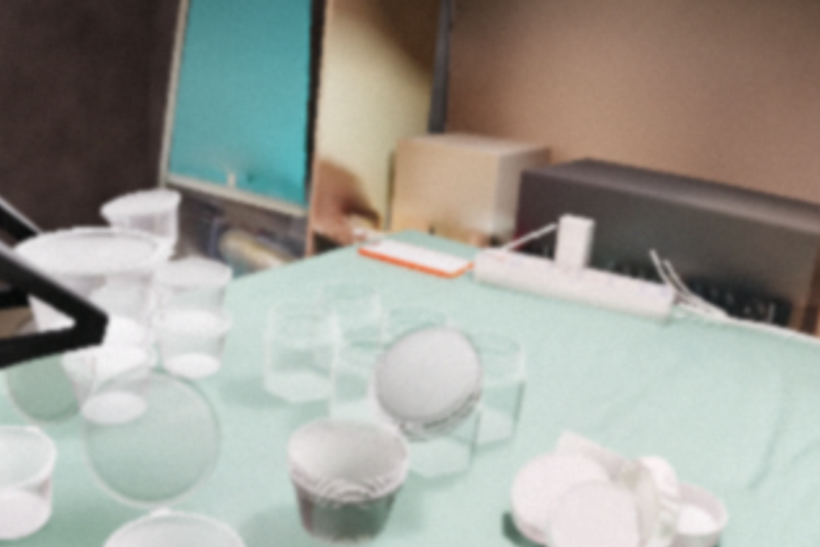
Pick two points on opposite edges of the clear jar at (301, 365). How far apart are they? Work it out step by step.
True size ≈ 8.7 cm
Opposite edges: (301, 299), (301, 402)
Apparent size = 402 − 299 = 103 px
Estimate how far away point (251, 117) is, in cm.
116.2
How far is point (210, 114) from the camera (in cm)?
123.9
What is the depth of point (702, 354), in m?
0.621
